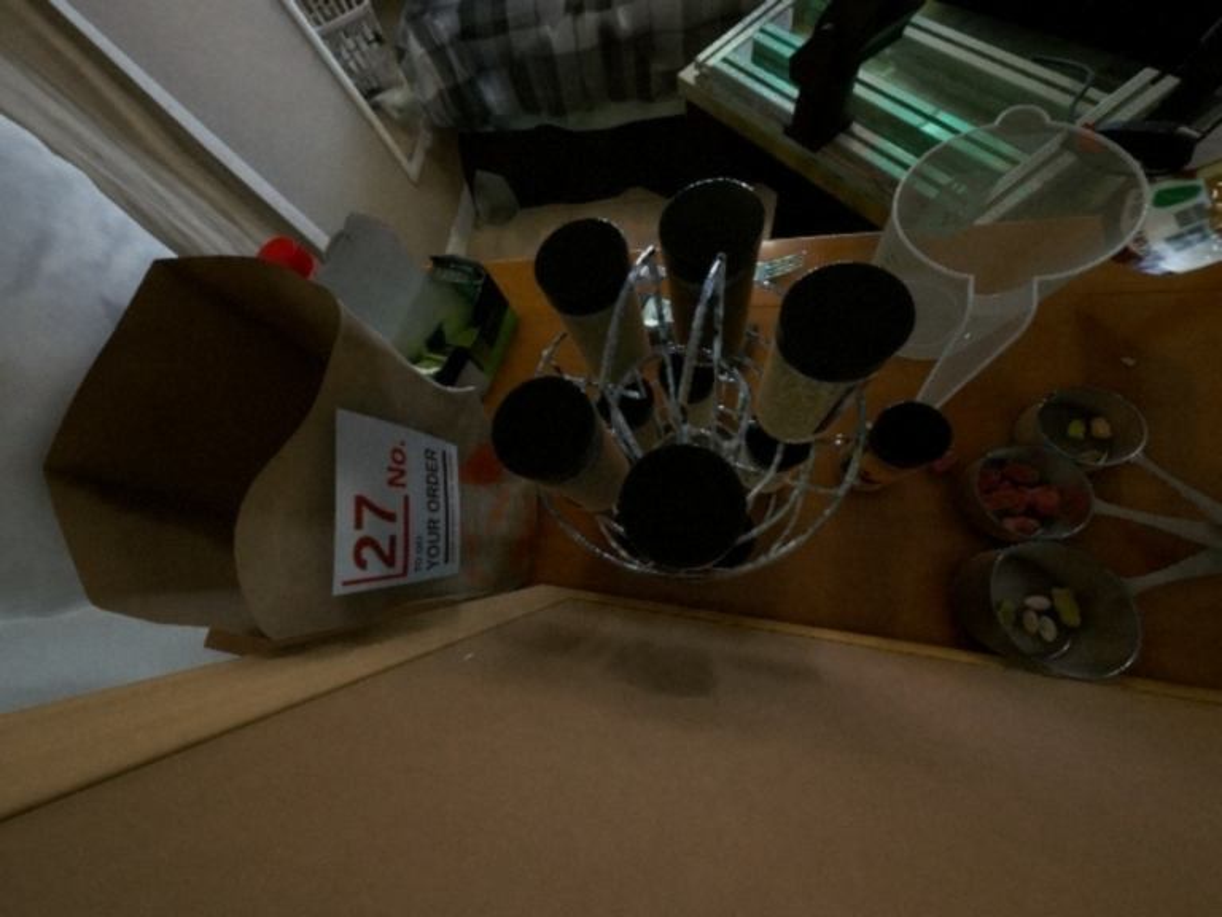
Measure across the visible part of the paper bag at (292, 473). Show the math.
True span ≈ 13.1 cm
Edges: (269, 639), (320, 285)
Span in the image = sqrt((320 - 269)^2 + (639 - 285)^2) = 358 px
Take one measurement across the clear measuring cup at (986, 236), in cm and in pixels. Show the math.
True span ≈ 12.8 cm
Edges: (919, 158), (1042, 300)
Span in the image = sqrt((1042 - 919)^2 + (300 - 158)^2) = 188 px
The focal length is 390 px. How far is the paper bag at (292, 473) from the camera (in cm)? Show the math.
Distance from the camera = focal length * true span / span in the image = 390 * 13.1 / 358 = 14.3 cm
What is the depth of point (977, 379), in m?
0.341
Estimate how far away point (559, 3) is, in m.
1.051
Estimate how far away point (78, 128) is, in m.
0.619
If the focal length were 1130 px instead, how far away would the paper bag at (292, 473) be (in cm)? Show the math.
Distance from the camera = focal length * true span / span in the image = 1130 * 13.1 / 358 = 41.3 cm
